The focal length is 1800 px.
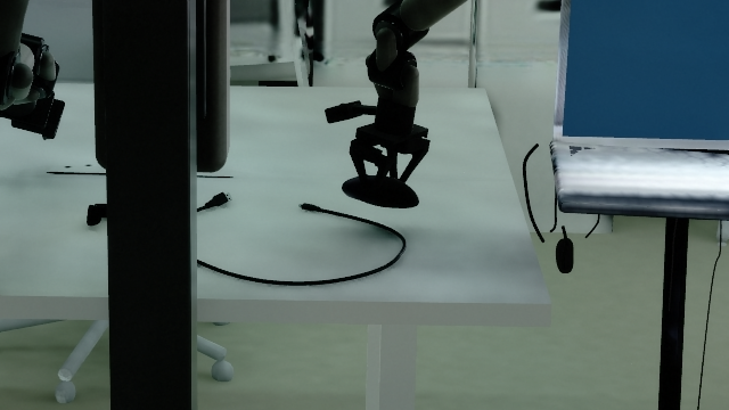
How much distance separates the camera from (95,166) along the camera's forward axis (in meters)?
2.928

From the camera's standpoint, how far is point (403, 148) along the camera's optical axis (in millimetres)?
2599

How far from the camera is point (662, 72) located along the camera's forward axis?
2.556 m

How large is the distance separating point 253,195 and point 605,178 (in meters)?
0.633

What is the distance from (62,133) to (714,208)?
129.1 cm

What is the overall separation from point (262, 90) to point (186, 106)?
1.370 m

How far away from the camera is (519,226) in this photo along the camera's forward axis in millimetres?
2696

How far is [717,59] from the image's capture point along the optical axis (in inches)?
100.48

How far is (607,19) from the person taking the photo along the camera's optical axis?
2.556 metres

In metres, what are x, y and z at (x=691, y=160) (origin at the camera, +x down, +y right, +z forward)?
(-0.063, 0.459, 2.527)

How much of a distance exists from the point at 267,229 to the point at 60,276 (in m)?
0.351

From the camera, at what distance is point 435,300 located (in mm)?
2373

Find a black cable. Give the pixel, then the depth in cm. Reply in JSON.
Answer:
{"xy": [322, 283], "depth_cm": 241.8}

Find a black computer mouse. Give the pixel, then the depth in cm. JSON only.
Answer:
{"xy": [401, 193], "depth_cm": 261.9}

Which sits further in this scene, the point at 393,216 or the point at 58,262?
the point at 393,216

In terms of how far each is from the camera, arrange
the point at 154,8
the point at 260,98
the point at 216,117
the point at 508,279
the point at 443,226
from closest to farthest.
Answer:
1. the point at 154,8
2. the point at 216,117
3. the point at 508,279
4. the point at 443,226
5. the point at 260,98

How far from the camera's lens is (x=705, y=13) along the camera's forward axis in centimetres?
255.0

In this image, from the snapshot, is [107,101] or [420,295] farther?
[420,295]

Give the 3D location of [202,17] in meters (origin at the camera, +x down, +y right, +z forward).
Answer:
(-0.232, -0.201, 2.235)
